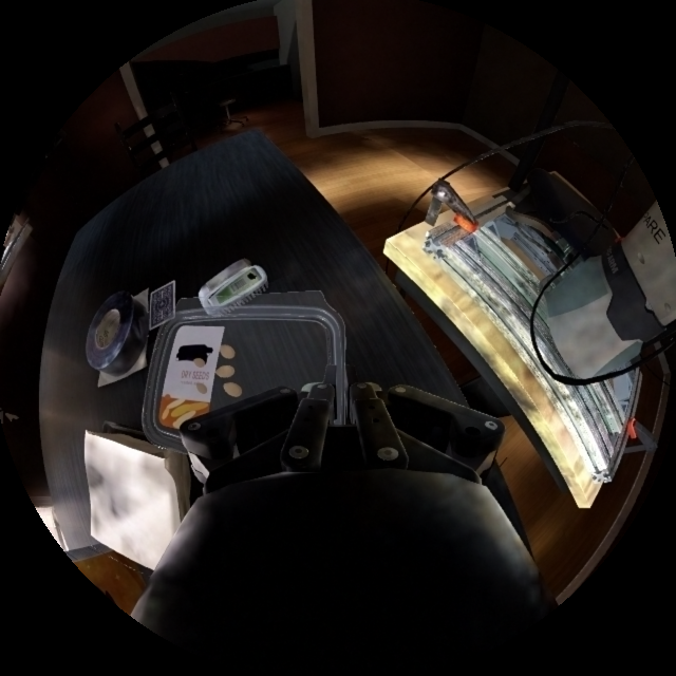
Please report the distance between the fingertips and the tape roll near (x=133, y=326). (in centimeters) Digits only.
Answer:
36
